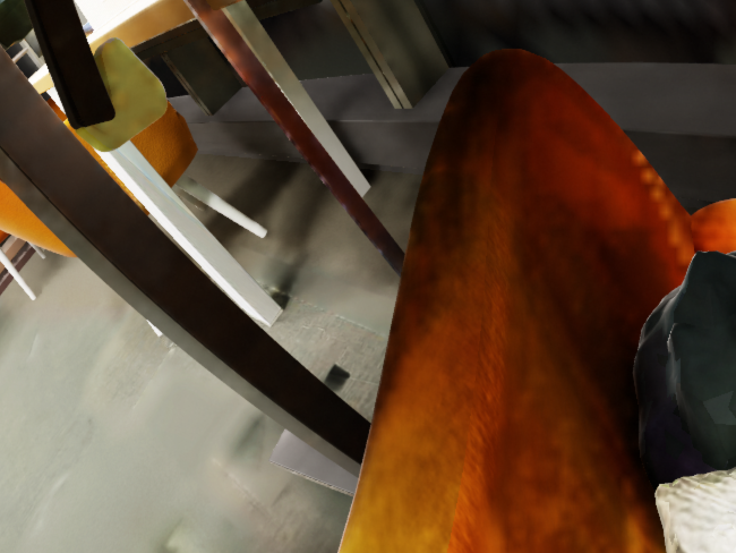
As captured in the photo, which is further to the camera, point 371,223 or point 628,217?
point 371,223

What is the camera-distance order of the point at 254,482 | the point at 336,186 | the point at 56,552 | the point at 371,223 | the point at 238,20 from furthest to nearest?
the point at 56,552
the point at 238,20
the point at 254,482
the point at 371,223
the point at 336,186

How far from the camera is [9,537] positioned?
4.333 ft

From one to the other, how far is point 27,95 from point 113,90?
106mm

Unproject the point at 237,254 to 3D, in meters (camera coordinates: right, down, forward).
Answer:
(-0.376, -0.059, 1.595)

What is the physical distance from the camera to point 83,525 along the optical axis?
119.1 cm

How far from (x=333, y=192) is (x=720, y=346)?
315 mm

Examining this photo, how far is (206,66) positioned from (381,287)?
1192mm

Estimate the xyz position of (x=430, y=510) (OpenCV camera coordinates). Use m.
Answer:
(0.015, 0.061, 0.138)

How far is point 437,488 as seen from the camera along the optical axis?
0.14m

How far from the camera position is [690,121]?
735 mm

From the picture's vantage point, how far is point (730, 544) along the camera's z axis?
5.82 inches

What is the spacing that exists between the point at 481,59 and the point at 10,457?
1.97 metres

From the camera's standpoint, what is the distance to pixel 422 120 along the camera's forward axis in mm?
1136

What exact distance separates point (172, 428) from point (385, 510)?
1233mm

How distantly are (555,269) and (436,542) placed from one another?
14.1 cm

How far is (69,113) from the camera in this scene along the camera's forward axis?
28.2 cm

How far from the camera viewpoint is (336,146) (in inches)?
53.28

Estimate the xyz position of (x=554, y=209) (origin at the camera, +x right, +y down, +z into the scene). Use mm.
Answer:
(89, -32, 258)

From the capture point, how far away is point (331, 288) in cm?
126.9

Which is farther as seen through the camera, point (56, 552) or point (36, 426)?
point (36, 426)

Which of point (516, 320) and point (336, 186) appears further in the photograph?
point (336, 186)

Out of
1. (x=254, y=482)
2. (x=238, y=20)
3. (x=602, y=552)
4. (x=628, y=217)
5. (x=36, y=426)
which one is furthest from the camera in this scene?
(x=36, y=426)
